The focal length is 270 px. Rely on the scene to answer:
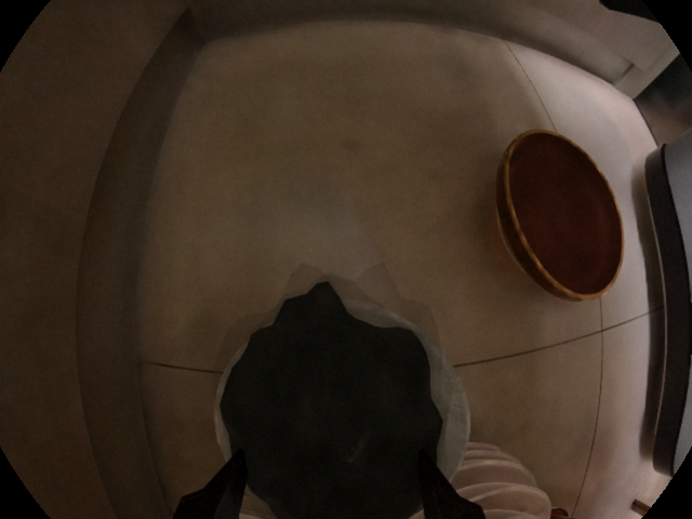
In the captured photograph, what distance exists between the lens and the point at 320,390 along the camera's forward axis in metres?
0.08

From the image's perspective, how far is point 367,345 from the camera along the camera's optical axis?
0.287 feet

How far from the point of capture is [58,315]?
0.359ft

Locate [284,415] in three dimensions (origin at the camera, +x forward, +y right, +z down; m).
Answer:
(0.075, -0.019, 0.050)

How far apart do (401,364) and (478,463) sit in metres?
0.12

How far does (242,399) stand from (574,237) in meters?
0.33

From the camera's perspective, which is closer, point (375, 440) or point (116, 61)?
point (375, 440)

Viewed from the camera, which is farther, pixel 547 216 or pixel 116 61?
pixel 547 216

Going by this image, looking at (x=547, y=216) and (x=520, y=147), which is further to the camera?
(x=547, y=216)

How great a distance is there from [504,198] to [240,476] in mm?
228

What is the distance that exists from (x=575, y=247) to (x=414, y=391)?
10.84 inches

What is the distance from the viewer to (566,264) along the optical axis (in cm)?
22.1

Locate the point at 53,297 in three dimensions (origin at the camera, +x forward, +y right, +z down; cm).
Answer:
(10.6, -20.1, 2.6)

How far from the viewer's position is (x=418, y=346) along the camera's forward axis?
89mm

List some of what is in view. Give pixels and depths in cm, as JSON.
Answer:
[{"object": "brown bowl", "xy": [553, 190], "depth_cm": 23.7}]

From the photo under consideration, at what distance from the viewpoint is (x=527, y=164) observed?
0.729 ft

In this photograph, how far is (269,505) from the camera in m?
0.07

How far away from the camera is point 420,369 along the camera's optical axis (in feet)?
0.27
